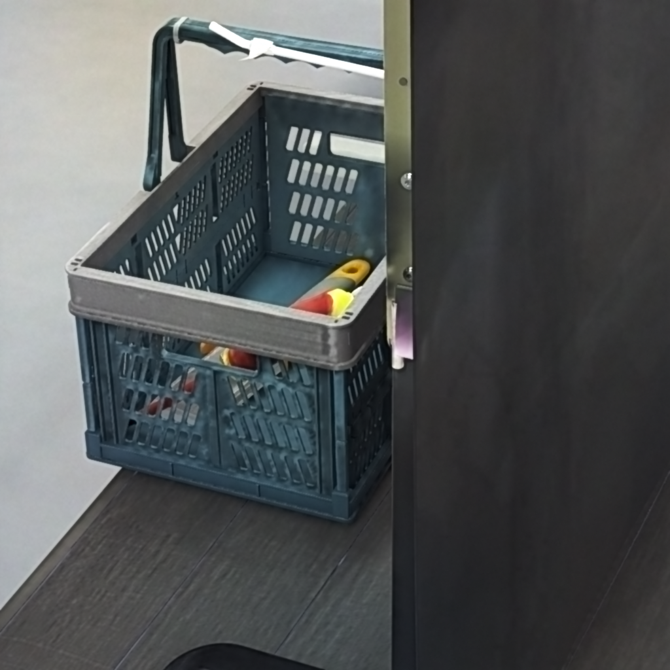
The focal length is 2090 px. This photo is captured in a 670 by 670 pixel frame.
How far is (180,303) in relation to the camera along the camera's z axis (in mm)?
1297

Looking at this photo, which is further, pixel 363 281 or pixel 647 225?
pixel 363 281

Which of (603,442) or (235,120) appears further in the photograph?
(235,120)

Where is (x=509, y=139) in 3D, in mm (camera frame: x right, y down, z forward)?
(78, -88, 940)

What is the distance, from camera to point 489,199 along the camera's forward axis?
93.7 cm

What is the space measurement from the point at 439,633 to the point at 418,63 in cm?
31.5

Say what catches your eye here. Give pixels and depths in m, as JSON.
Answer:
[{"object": "basket", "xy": [298, 464], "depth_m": 1.337}]

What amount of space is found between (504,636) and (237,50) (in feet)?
1.490

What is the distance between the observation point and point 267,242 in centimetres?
161.3

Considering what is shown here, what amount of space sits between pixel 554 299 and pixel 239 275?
1.862 ft

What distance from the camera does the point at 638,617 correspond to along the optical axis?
1259mm

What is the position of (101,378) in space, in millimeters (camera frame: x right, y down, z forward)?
(-153, 28, 1367)

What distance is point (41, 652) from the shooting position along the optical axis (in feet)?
4.063

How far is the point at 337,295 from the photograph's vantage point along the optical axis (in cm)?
131.9

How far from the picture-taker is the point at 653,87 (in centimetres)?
114.9

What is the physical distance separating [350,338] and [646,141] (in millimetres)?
224

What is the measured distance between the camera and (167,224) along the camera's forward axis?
4.730 feet

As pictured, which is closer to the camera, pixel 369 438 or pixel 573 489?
pixel 573 489
